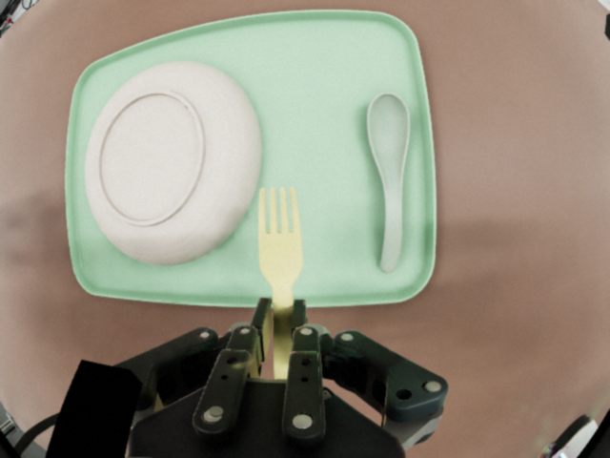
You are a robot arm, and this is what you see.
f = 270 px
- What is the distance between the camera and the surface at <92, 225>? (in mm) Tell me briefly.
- Roughly 225 mm.
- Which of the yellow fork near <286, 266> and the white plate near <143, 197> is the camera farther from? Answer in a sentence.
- The white plate is the farther one.
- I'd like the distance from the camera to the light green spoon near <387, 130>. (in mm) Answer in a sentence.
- The depth is 203 mm.
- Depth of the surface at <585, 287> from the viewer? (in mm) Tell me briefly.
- Somewhere near 220 mm.
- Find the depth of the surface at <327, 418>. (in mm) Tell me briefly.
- Around 66 mm.
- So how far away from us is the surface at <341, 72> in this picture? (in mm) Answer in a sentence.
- The surface at <341, 72> sits about 203 mm away.
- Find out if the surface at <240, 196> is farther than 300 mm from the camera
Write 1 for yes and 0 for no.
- 0
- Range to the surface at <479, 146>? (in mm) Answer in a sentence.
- That's 210 mm.
